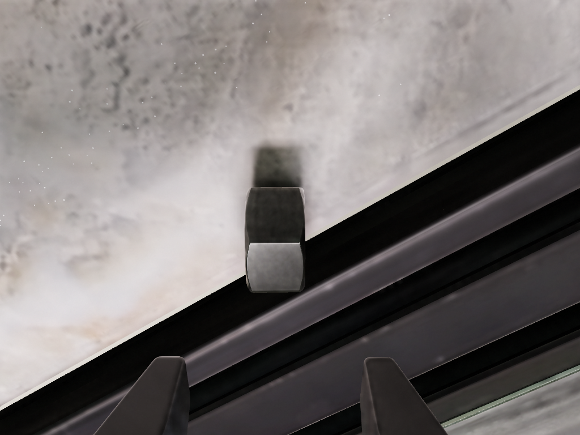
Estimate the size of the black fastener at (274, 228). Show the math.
True size ≈ 2.0 cm
Edge pixels: (274, 187), (274, 292)
Size in the image = 292 - 187 = 105 px
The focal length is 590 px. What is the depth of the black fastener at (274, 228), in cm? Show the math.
Depth = focal length · true size / size in the image = 590 · 2.0 / 105 = 11.2 cm
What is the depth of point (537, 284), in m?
0.139
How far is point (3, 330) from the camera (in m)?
0.148
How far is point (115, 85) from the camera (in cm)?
11.6
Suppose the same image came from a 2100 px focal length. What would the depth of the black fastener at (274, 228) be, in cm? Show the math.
Depth = focal length · true size / size in the image = 2100 · 2.0 / 105 = 40.0 cm
